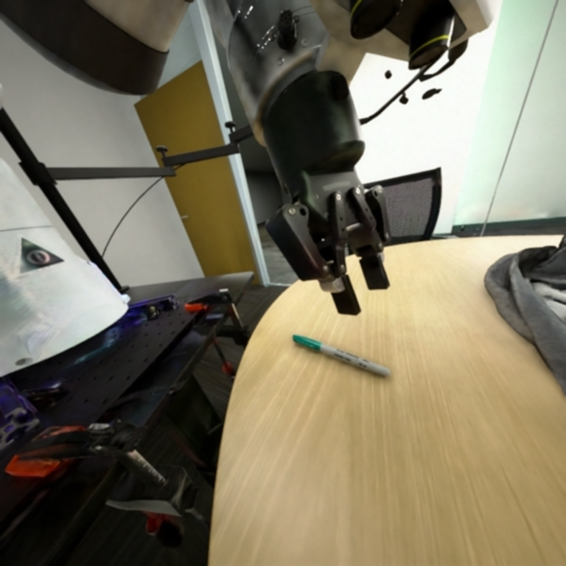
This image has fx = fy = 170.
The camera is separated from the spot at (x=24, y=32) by 0.093 m.
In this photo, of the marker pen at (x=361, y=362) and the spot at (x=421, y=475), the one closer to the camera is the spot at (x=421, y=475).
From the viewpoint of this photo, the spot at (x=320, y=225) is 0.142 m away.
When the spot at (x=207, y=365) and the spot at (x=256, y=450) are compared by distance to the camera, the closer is the spot at (x=256, y=450).
